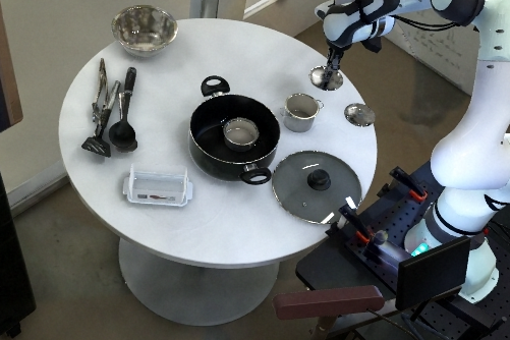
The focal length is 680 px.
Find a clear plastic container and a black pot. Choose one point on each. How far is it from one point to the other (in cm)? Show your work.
Clear plastic container: at (167, 183), depth ≈ 181.8 cm
Black pot: at (203, 152), depth ≈ 176.8 cm
Offset across the image ≈ 12.3 cm
Depth offset = 181.8 - 176.8 = 5.0 cm
Distance = √(offset across the image² + depth offset²) = √(12.3² + 5.0²) = 13.3 cm
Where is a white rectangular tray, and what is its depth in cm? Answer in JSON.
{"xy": [188, 193], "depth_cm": 179.1}
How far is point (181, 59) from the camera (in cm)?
209.8
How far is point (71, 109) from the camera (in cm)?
195.2
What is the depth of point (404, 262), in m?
1.047
